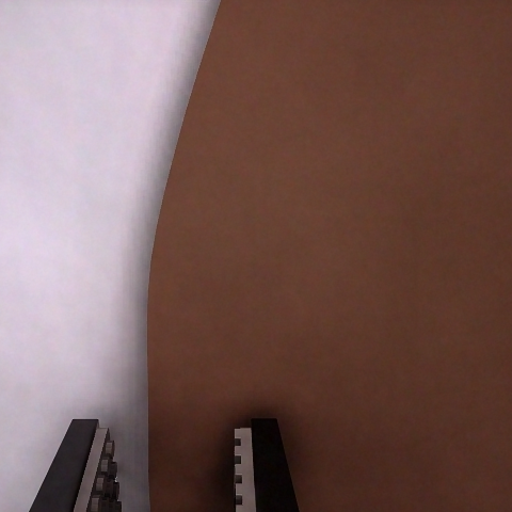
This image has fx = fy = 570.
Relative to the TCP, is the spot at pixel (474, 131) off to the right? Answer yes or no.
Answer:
yes
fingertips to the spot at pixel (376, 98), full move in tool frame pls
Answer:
right 1.2 in, up 2.7 in, forward 0.3 in
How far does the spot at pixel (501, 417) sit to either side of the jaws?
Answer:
right 2.4 in
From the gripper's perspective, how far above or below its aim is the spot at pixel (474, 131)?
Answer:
up 2.5 in
